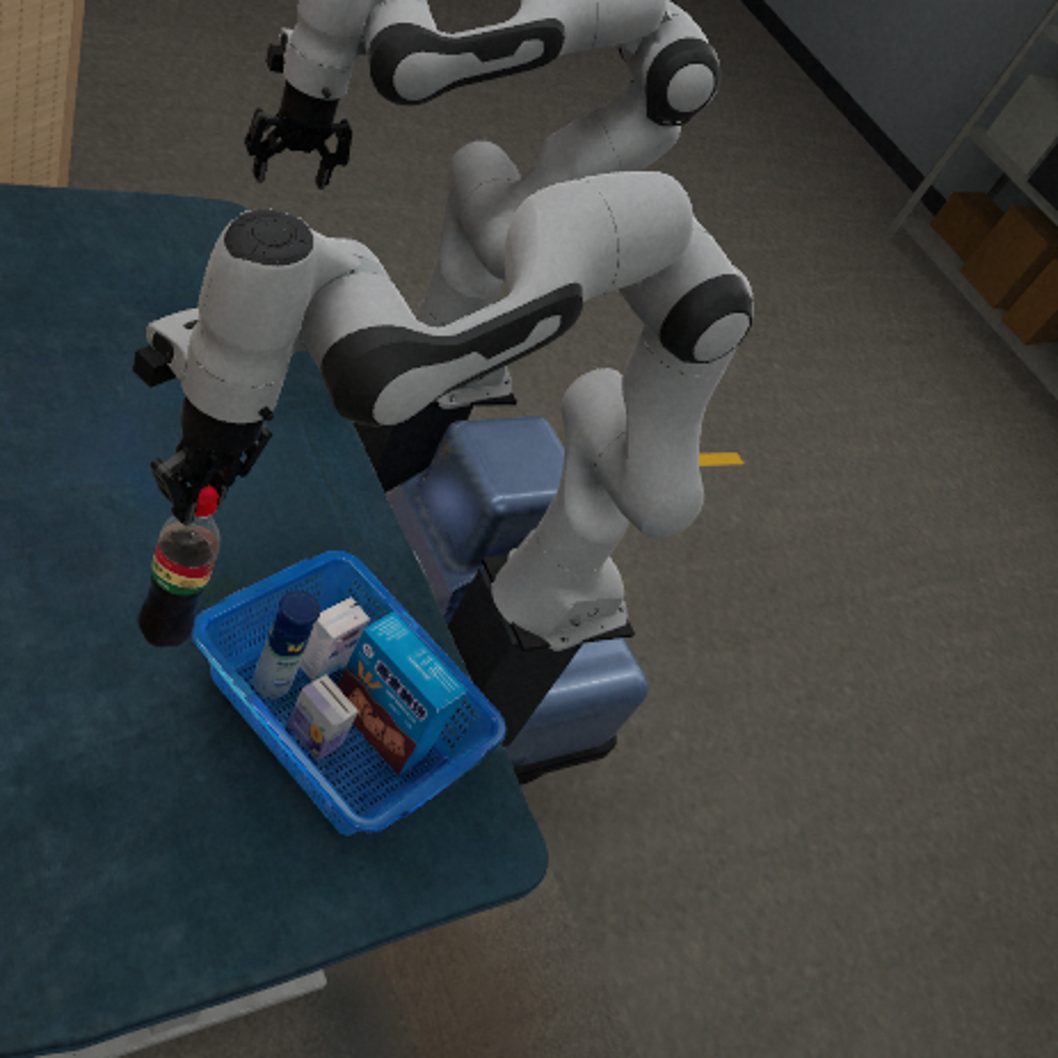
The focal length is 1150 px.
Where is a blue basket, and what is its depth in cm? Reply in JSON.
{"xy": [243, 656], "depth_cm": 151.0}
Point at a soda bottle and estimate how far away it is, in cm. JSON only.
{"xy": [165, 606], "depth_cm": 126.0}
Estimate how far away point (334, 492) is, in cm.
175.6
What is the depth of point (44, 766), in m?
1.335
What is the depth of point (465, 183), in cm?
174.3
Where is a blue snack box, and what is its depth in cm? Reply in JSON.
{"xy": [391, 666], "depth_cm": 139.4}
